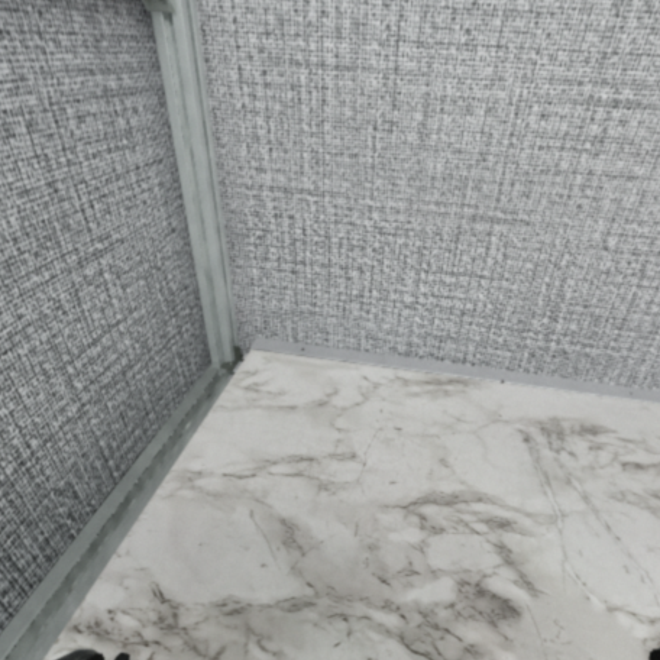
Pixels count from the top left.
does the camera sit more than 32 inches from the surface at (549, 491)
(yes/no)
No
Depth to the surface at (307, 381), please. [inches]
21.1
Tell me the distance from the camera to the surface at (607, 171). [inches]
18.2
